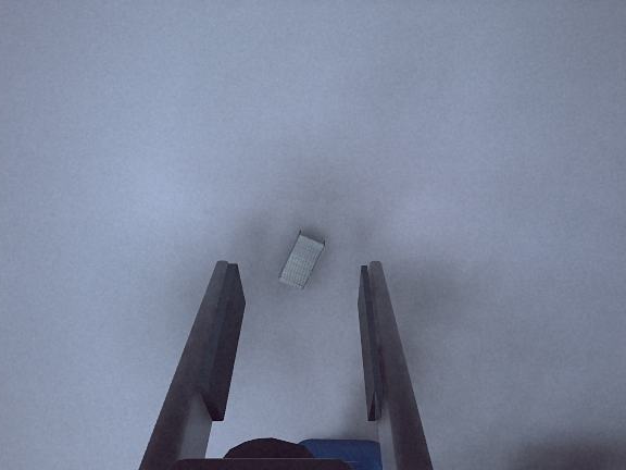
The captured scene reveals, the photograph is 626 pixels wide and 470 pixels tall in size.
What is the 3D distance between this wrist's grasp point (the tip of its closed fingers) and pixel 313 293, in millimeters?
44

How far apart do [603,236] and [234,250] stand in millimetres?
164

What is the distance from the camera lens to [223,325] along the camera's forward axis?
10.8 centimetres

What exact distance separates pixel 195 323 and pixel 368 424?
13.5 cm

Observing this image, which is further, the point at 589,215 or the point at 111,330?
the point at 111,330

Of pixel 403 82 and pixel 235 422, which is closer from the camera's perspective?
pixel 403 82

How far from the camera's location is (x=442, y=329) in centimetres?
18.0

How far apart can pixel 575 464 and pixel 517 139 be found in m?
0.186

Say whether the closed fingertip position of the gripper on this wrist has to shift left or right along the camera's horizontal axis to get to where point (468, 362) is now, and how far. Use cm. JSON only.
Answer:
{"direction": "right", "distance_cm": 8.2}

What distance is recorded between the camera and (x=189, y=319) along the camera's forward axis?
0.595 feet

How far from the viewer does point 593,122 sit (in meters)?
0.148

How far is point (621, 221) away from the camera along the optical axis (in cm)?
16.1

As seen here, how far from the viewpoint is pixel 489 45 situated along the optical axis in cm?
14.0

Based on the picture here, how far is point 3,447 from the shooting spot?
210mm

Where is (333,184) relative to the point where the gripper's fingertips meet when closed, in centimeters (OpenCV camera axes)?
(1.3, -3.8, 2.6)

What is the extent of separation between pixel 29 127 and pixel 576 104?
0.714 ft

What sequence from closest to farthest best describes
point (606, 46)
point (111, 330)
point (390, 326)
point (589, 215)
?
point (390, 326), point (606, 46), point (589, 215), point (111, 330)

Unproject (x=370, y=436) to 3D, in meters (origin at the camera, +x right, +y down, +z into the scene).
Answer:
(0.031, 0.109, 0.203)

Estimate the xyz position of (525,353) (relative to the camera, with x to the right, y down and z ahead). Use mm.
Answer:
(105, 58, 184)

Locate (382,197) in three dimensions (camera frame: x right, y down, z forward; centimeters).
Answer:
(2.9, -1.6, 16.0)

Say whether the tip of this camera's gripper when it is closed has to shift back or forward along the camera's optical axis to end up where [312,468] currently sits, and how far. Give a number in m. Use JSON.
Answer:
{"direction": "back", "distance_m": 0.087}

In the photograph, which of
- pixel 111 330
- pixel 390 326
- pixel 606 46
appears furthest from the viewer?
pixel 111 330

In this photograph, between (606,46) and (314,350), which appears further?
(314,350)

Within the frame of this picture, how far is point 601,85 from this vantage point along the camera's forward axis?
14.4cm

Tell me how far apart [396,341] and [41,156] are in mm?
157

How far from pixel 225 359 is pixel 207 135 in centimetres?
8.9

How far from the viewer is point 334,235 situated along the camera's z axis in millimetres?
166
